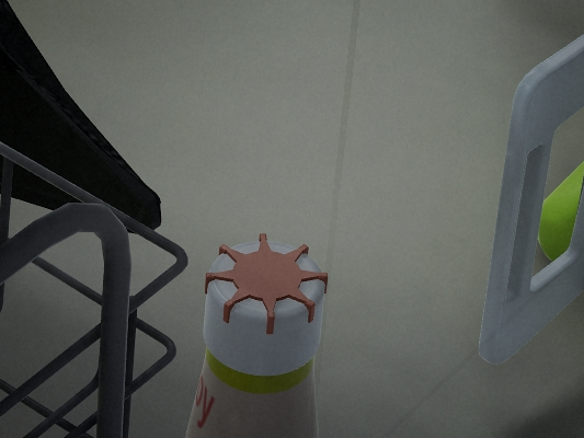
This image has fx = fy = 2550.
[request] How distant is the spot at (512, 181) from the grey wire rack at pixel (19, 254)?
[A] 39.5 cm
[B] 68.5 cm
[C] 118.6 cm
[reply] [A] 39.5 cm
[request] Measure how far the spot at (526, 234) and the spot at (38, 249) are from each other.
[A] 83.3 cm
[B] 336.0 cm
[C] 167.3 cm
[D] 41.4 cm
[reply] [D] 41.4 cm
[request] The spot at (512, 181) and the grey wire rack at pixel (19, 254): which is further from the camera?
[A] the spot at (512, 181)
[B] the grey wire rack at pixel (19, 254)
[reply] [A] the spot at (512, 181)
